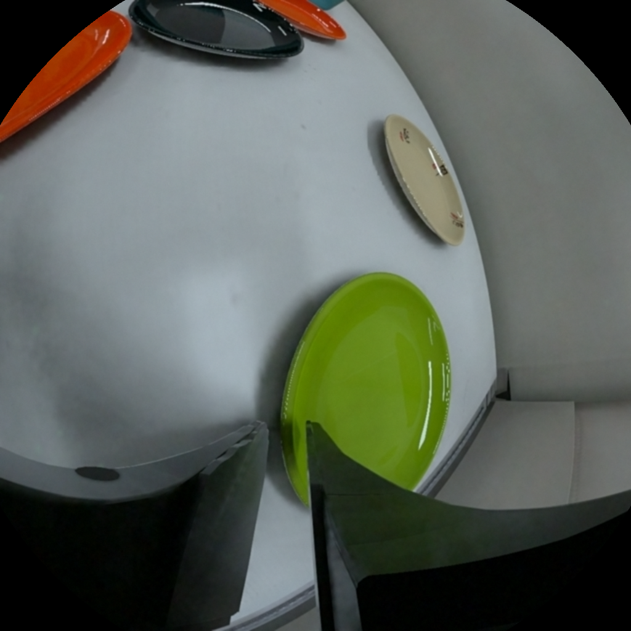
Query: the move, not forward, that aims the claw at the spot at (265, 228)?
Result: About 1.3 cm to the left and 5.7 cm up.
Query: How far to go forward till I'm level with the beige plate at pixel (410, 159)?
Result: Close to 20.0 cm.
Query: Which gripper-frame move puts the fingers right at the spot at (266, 34)?
Result: It needs 3.2 cm to the left, 23.2 cm up and 15.7 cm forward.
Query: to point at the beige plate at pixel (410, 159) how must the gripper move in left right and up down
Result: That's 10.7 cm to the right and 11.4 cm up.
